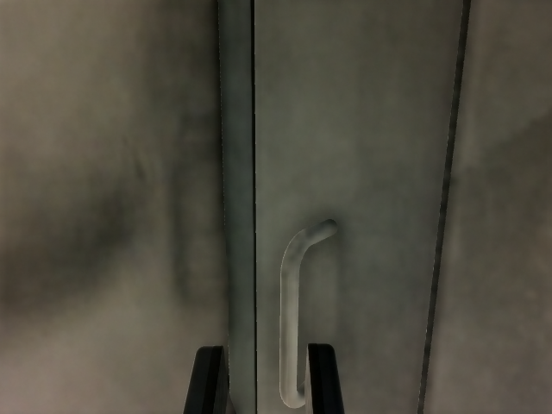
tool tip to the point at <26, 120> along axis (cm) = 3
the point at <238, 34> distance (gripper tips) (cm) = 13
the point at <517, 90> horizontal side vs hand = right
fingertip aim correction toward the point at <26, 120> (cm; use signs: + is right and down) = -7, -6
Hand cam up/down from the gripper axis for the point at <517, 90> = up
